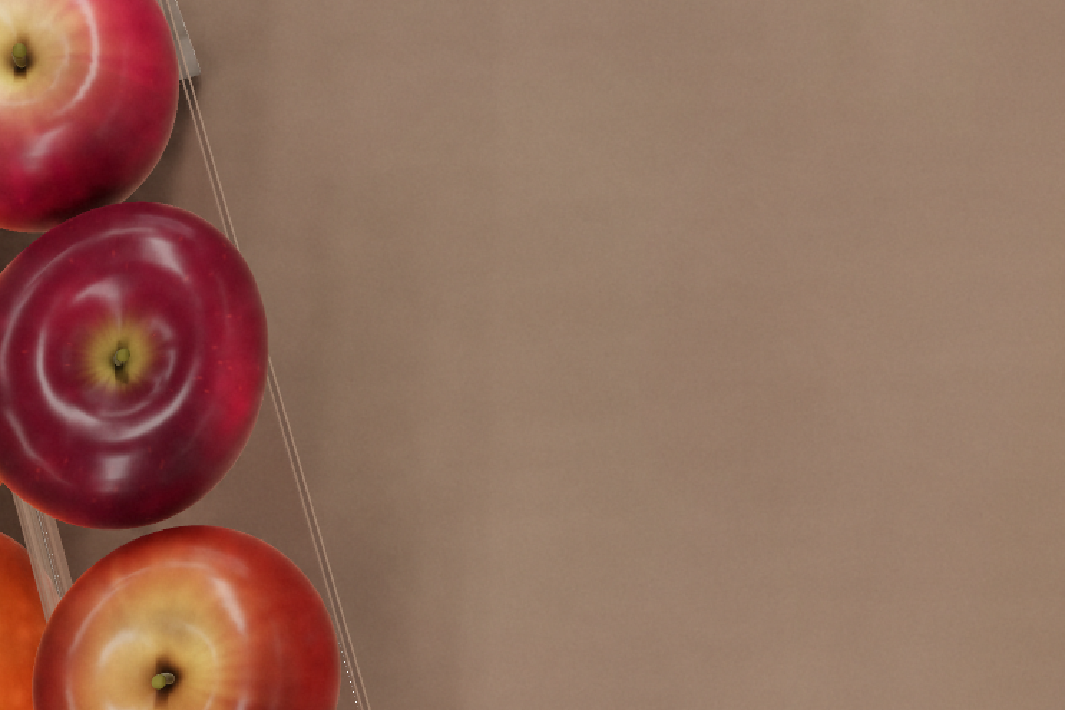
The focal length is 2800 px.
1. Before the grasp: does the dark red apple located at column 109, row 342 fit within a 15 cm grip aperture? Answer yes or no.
Yes.
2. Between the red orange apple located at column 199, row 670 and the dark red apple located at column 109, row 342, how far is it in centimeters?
9 cm.
